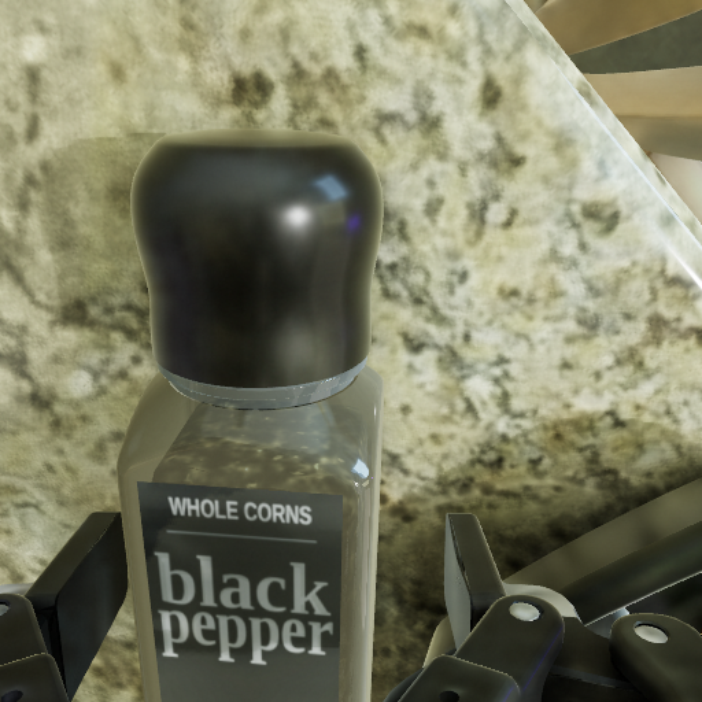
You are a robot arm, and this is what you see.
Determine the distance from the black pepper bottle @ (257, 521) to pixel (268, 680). 1.6 inches
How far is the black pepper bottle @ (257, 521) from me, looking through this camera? 5.2 inches
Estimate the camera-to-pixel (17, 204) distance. 6.6 inches
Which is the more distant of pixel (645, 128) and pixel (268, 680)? pixel (645, 128)
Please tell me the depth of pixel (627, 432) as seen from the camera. 7.0 inches
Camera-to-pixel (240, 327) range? 4.8 inches
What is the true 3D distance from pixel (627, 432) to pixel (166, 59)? 5.7 inches
